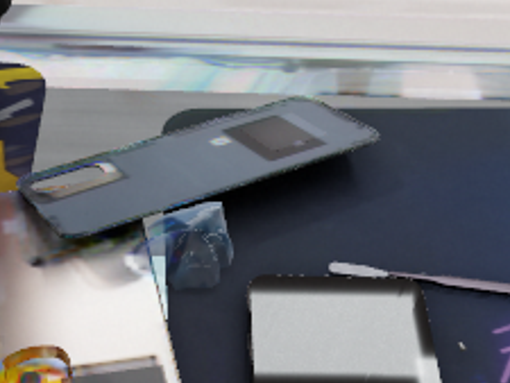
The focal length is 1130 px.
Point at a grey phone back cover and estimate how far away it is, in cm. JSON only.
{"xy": [255, 134], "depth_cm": 54.6}
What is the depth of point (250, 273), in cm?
49.1
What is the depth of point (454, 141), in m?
0.565
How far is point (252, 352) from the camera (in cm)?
44.5
